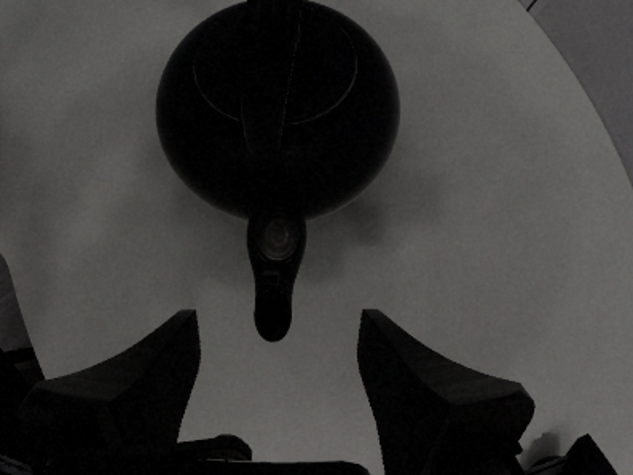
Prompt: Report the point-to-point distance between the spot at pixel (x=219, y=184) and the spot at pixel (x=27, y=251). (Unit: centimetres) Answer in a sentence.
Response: My estimate is 18.4 cm.

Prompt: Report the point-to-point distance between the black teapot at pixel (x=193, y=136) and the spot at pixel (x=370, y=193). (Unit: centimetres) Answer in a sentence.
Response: My estimate is 12.4 cm.

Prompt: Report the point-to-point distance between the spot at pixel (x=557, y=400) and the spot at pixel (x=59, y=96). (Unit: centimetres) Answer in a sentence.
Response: My estimate is 49.2 cm.

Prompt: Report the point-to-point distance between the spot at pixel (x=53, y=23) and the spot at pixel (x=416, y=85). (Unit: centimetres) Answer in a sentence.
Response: My estimate is 36.0 cm.

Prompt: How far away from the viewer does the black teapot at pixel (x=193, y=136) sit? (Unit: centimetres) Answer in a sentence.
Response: It's 13.4 cm away.

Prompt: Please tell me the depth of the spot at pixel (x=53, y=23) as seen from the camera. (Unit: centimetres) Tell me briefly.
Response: Roughly 22.5 cm from the viewpoint.

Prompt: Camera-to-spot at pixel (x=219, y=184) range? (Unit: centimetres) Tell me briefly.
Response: 14.4 cm.

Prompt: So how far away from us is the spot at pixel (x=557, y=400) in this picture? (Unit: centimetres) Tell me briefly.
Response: Roughly 21.2 cm from the viewpoint.

